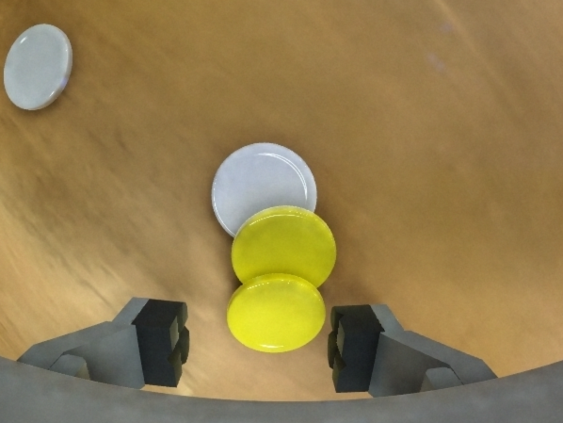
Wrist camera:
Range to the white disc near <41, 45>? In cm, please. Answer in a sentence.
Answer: It's 8.6 centimeters away.
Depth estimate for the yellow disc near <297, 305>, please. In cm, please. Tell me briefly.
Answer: 9.9 centimeters from the camera.
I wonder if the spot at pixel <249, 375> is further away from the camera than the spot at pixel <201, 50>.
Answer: Yes.
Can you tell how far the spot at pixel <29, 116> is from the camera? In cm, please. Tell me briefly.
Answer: 9.4 centimeters from the camera.
